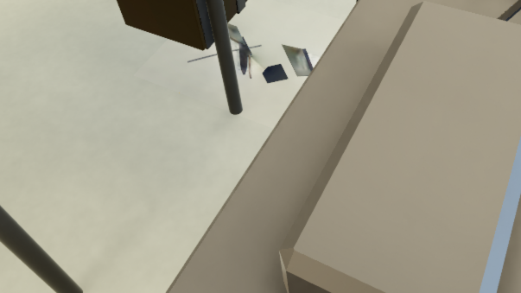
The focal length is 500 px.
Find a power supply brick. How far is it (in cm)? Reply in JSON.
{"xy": [421, 149], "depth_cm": 16.9}
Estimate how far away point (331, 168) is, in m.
0.168
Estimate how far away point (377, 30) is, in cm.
26.3
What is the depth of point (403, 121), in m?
0.178
